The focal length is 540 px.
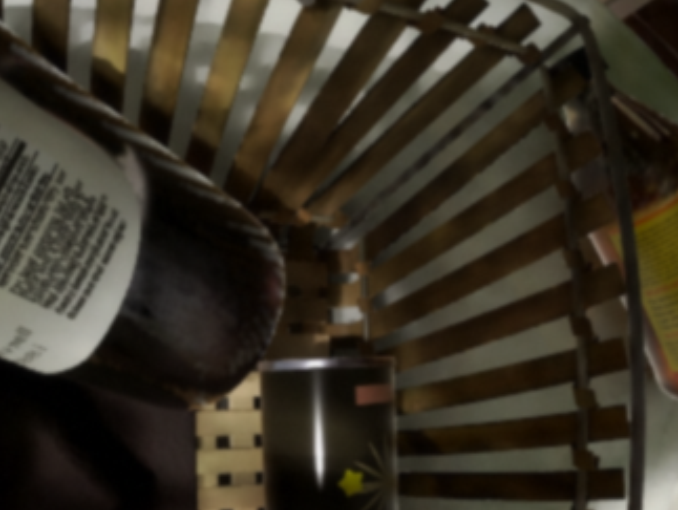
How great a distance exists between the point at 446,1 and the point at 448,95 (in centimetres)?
13.8

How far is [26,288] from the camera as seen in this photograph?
3.34 inches

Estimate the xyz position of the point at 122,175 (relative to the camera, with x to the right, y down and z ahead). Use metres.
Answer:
(-0.041, -0.016, 0.097)

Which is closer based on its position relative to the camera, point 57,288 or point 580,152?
point 57,288

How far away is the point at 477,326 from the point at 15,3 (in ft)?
0.682

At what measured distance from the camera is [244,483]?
16.4cm

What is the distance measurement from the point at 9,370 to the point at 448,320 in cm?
16.2

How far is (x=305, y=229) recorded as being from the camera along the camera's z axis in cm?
18.8

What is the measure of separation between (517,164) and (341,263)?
0.114 m

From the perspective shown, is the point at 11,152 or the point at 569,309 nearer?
the point at 11,152

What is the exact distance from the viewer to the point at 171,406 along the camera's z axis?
124 mm

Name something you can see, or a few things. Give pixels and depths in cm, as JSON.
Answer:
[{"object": "slatted basket", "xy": [307, 166], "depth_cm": 16.5}]

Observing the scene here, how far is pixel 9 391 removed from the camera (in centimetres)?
12.4

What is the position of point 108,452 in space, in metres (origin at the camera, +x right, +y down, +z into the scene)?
(-0.067, 0.057, 0.140)

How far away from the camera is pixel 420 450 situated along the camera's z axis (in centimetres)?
15.9

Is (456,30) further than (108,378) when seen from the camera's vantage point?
Yes

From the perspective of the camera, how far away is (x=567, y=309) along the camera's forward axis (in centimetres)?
13.3

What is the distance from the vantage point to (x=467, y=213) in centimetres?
16.1
